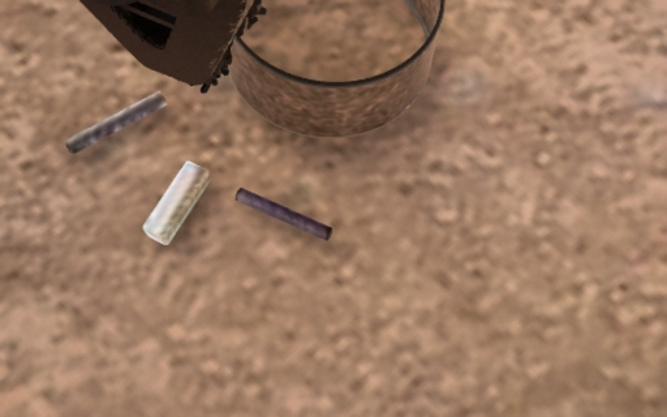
**How far off is the small grey rod at x=149, y=103 from whoever took this picture in centimetres? Digits only.**
28

**What depth would a depth sensor at the camera report for the point at x=279, y=94 in centimetres? Digits only.**
27

**What's the z-distance of the small dark purple rod at x=278, y=209 from the camera in centimetres? Digits only.**
27

**Estimate depth: the point at x=253, y=72. Use centimetres. Digits only.**
27

**Estimate how far from the lens the point at x=81, y=132 is. Use centimetres. Digits only.**
28

**For the log: distance between the rusty brown ring at x=336, y=108 and the point at x=257, y=98 in centimetres? Digits only.**
2

**How far does the camera sit from the rusty brown ring at x=336, y=108 in centimetres? Digits only.**
27

